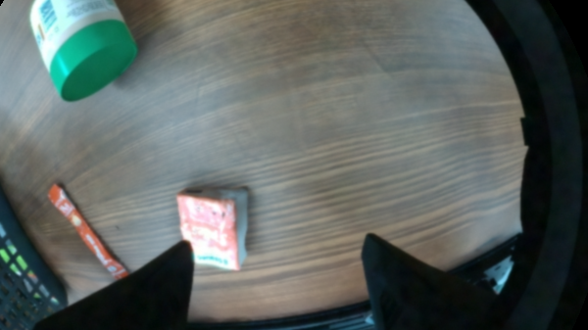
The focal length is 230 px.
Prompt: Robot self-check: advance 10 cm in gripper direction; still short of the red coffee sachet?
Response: no

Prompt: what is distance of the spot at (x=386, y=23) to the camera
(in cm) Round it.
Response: 12

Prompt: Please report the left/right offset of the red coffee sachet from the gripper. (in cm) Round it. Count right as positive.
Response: -27

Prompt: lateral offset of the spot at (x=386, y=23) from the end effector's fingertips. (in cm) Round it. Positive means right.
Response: 8

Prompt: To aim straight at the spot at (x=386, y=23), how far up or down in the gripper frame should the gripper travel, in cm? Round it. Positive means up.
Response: 12

